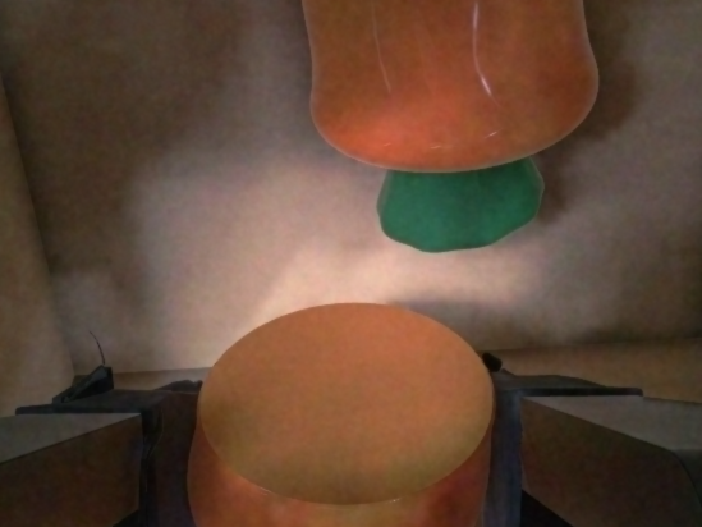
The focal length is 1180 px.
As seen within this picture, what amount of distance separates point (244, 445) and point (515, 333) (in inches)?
3.04

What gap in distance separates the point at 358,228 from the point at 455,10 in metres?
0.06

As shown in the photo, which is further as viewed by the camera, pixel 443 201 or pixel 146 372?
pixel 146 372

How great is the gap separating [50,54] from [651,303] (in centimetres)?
9.7

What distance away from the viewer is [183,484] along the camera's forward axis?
12.9 centimetres

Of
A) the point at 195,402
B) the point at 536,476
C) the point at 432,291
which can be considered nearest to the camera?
the point at 536,476

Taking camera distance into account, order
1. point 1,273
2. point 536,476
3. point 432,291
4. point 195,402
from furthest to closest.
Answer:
point 432,291 → point 1,273 → point 195,402 → point 536,476

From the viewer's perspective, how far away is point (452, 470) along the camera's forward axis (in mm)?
113

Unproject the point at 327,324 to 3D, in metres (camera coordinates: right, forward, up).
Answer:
(-0.003, 0.131, -0.007)

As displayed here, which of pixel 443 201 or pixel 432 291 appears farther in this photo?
pixel 432 291

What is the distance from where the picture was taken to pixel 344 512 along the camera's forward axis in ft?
0.36

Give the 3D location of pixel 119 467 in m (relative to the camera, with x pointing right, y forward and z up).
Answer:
(-0.021, 0.108, -0.019)

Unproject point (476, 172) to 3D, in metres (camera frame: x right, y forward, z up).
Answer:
(0.015, 0.143, 0.011)

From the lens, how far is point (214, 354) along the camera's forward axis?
7.41 inches

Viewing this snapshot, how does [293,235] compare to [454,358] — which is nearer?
[454,358]

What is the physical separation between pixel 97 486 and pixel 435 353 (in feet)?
0.13

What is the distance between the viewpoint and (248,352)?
0.422ft

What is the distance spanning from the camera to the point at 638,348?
18.4 cm

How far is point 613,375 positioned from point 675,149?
0.117 feet

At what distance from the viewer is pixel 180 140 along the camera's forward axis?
16.9 cm

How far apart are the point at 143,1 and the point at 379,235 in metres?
0.05

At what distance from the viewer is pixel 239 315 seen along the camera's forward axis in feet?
0.60

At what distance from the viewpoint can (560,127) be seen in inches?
5.21
